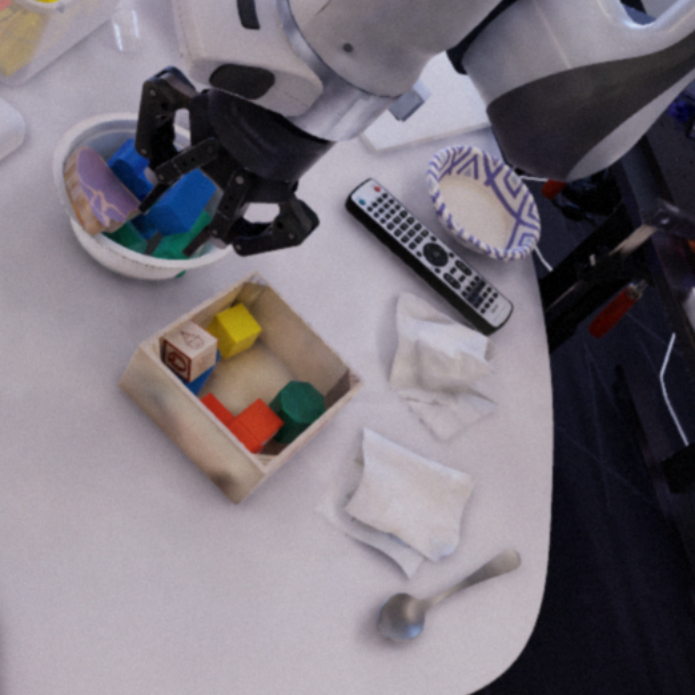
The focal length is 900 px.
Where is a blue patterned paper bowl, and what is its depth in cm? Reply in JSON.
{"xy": [462, 192], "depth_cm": 103.4}
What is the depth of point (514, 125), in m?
0.507
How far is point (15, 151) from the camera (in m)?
0.749
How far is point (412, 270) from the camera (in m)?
0.933
